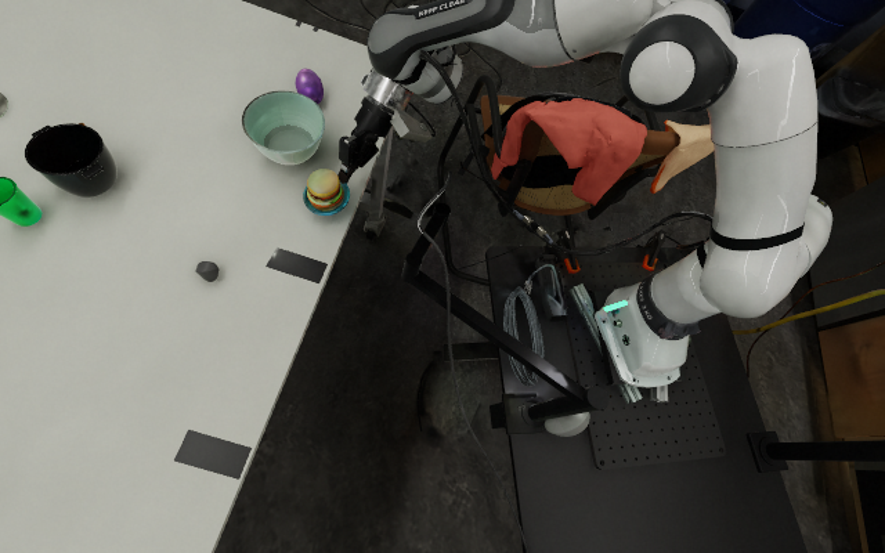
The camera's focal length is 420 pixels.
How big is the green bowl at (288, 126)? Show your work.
True span: about 16.1 cm
Edge pixels: (243, 127), (324, 127)
Span in the image = 324 - 243 = 81 px
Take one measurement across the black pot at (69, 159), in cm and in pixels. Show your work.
True span: about 12.1 cm
Edge pixels: (53, 183), (95, 130)
Span in the image = sqrt((95 - 53)^2 + (183 - 130)^2) = 68 px
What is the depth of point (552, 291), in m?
0.952
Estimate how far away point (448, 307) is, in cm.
61.4
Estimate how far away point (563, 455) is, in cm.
85.4
